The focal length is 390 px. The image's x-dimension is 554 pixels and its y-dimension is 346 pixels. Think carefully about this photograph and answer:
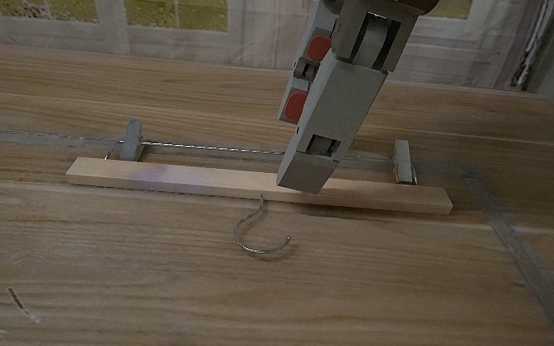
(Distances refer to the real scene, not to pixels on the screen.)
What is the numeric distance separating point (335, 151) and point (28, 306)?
232 millimetres

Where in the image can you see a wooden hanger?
(180, 175)

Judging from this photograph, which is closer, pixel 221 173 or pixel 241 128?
pixel 221 173

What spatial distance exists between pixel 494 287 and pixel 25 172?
416 mm

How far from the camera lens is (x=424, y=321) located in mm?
268

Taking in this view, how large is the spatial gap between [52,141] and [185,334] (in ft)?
0.906

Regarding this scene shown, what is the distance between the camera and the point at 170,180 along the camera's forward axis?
346 mm

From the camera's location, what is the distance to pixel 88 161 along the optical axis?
1.174 ft

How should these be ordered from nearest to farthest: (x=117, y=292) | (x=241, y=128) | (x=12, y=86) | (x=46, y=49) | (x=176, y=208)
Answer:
1. (x=117, y=292)
2. (x=176, y=208)
3. (x=241, y=128)
4. (x=12, y=86)
5. (x=46, y=49)

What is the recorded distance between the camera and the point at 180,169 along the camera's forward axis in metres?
0.361

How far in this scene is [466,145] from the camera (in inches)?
18.78

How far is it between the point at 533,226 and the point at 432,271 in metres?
0.132

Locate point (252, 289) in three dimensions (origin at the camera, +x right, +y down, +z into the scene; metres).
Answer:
(-0.018, 0.084, 0.276)

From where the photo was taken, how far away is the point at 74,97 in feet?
1.594

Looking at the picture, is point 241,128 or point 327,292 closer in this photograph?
point 327,292

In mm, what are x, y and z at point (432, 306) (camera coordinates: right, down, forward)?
(112, 96, 279)

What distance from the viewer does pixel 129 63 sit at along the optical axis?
59.3 cm

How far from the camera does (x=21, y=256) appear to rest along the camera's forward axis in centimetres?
27.9
